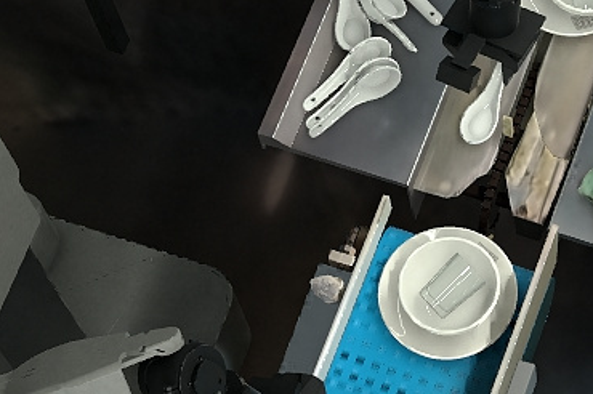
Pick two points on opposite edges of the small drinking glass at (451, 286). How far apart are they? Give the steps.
True size ≈ 6.2 cm
Endpoints: (432, 307), (471, 267)
Size in the image = sqrt((471 - 432)^2 + (307 - 267)^2) = 56 px
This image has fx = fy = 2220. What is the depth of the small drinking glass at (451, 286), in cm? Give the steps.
Distance from the camera = focal length * true size / size in the image = 2220 * 6.2 / 56 = 245.8 cm
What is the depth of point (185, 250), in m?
3.49
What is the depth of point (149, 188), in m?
3.54
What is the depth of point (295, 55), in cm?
265.1
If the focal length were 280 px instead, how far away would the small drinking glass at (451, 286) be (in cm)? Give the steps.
Distance from the camera = focal length * true size / size in the image = 280 * 6.2 / 56 = 31.0 cm
